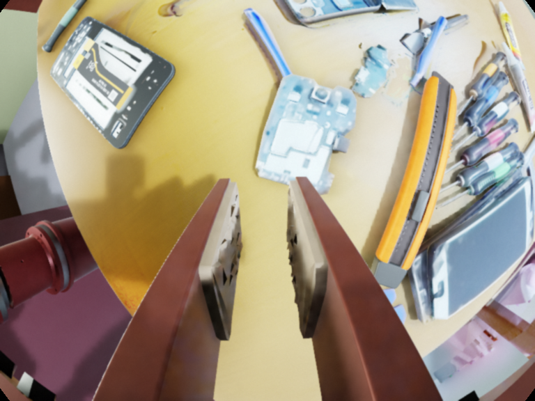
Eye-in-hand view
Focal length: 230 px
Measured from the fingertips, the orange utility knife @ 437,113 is 14 cm away.
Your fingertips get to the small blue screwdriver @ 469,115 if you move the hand 16 cm to the right, 4 cm up and 7 cm forward.
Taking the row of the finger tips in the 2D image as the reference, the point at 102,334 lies below it.
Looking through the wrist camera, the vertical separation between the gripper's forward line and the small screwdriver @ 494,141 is 3 cm up.
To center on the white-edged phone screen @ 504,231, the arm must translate right.
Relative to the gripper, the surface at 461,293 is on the right.
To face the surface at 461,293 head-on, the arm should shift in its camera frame down.
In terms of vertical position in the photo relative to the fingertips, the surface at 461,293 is further down.
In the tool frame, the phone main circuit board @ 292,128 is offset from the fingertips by 2 cm to the right, 2 cm up and 7 cm forward.
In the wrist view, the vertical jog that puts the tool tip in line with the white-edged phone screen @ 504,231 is 4 cm down.
